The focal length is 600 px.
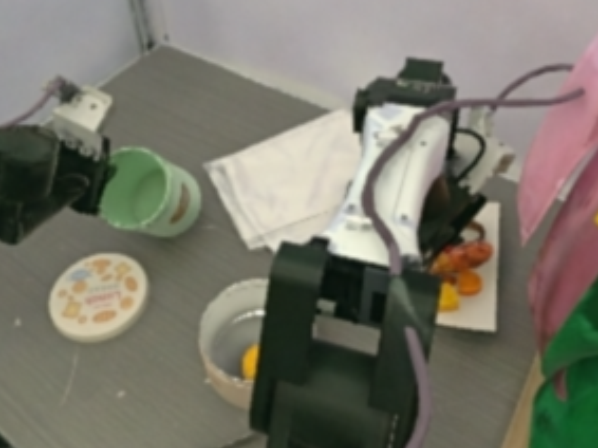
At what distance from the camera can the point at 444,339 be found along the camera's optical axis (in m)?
0.775

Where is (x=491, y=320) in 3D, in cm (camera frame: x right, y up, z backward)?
(22.6, -11.1, -76.4)

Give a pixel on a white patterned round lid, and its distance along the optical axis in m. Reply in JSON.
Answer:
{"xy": [102, 299], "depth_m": 0.803}

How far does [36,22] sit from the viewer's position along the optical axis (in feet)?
3.397

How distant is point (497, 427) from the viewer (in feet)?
2.313

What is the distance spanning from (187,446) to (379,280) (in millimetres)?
443

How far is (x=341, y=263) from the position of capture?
1.157 ft

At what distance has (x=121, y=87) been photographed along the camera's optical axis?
114.3cm

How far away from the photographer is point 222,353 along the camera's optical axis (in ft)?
2.481

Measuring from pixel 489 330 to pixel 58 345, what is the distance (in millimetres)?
538

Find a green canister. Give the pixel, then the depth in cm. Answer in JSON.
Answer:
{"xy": [127, 201], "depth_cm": 86.6}

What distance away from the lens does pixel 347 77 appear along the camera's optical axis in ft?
3.416

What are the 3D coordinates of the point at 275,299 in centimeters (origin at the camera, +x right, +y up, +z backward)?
(-1.5, -4.0, -34.1)

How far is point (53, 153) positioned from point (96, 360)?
320 millimetres

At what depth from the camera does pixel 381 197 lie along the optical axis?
388 mm
